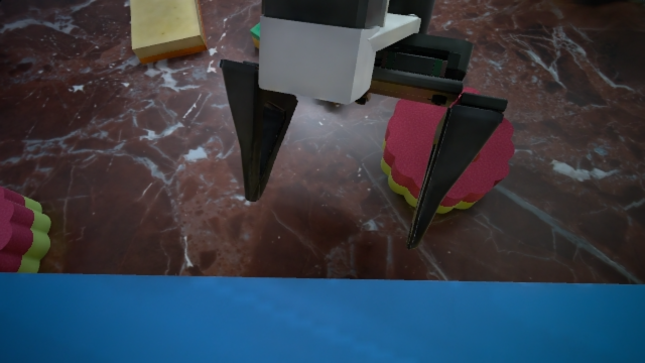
<question>Could you check which is nearer to the camera, pixel (358, 77) or pixel (547, 333)?</question>
<answer>Pixel (358, 77)</answer>
<question>is the camera less than 300mm away from pixel (52, 350)</question>
<answer>Yes</answer>
<question>Now determine: pixel (559, 81) or pixel (543, 263), which is farther from the camera?</question>
<answer>Pixel (559, 81)</answer>
<question>So how far away from us is pixel (66, 84) in this picture?</question>
<answer>About 355mm</answer>
<question>Give me the depth of pixel (317, 118).</question>
<answer>About 329mm</answer>
<question>Pixel (317, 118) is how far from pixel (543, 263)?</question>
<answer>About 227mm</answer>
